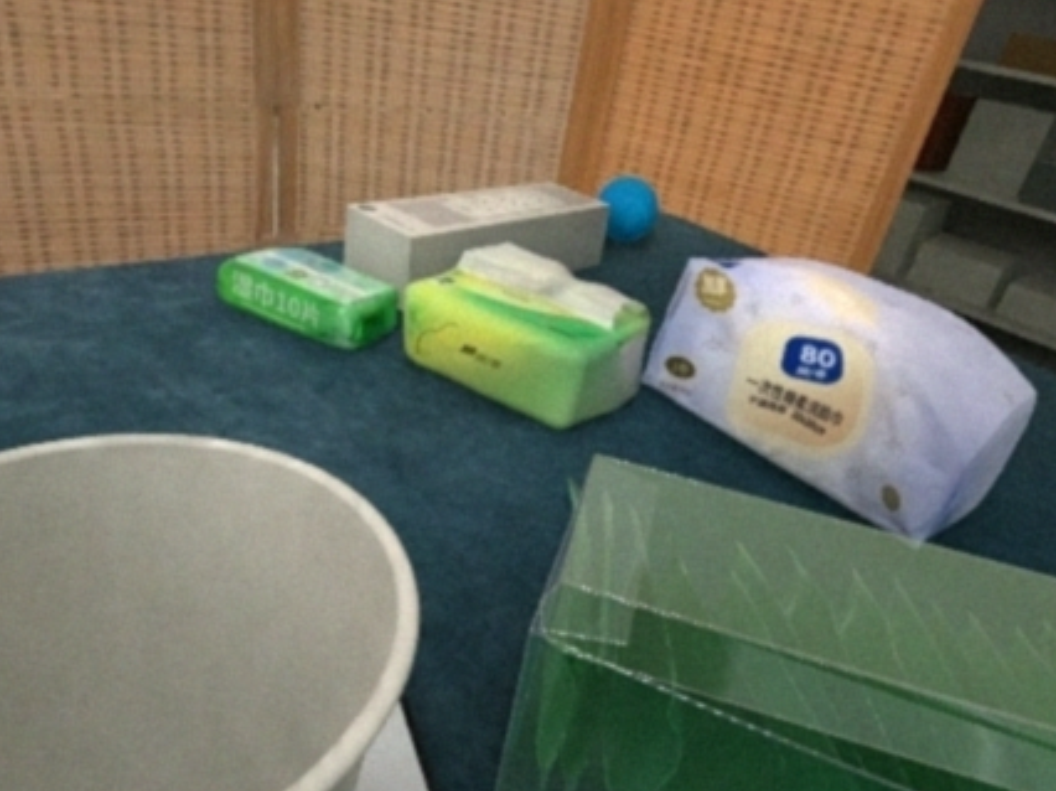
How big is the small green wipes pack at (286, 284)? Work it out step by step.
Physical span ≈ 12.6 cm
Opposite edges: (226, 260), (394, 328)
Apparent span = √((394 - 226)² + (328 - 260)²) = 181 px
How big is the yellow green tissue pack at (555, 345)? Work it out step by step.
Physical span ≈ 16.0 cm
Opposite edges: (419, 280), (639, 385)
Apparent span = √((639 - 419)² + (385 - 280)²) = 244 px
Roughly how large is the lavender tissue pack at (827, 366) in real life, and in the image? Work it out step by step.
Physical span ≈ 21.4 cm
Opposite edges: (682, 277), (1001, 472)
Apparent span = √((1001 - 682)² + (472 - 277)²) = 374 px
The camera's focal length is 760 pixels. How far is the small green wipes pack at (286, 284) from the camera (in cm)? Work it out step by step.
Depth = focal length × physical span / apparent span = 760 × 12.6 / 181 = 52.9 cm
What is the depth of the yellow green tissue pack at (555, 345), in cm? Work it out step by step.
Depth = focal length × physical span / apparent span = 760 × 16.0 / 244 = 49.8 cm
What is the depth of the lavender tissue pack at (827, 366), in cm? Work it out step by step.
Depth = focal length × physical span / apparent span = 760 × 21.4 / 374 = 43.5 cm
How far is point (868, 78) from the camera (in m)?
1.06
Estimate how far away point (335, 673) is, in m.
0.12
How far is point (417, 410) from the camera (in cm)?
46.3
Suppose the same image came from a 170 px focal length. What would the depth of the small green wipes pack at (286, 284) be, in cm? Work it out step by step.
Depth = focal length × physical span / apparent span = 170 × 12.6 / 181 = 11.8 cm
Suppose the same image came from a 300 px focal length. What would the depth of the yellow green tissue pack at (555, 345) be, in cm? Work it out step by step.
Depth = focal length × physical span / apparent span = 300 × 16.0 / 244 = 19.7 cm
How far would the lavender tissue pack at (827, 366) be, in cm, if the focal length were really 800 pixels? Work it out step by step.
Depth = focal length × physical span / apparent span = 800 × 21.4 / 374 = 45.8 cm
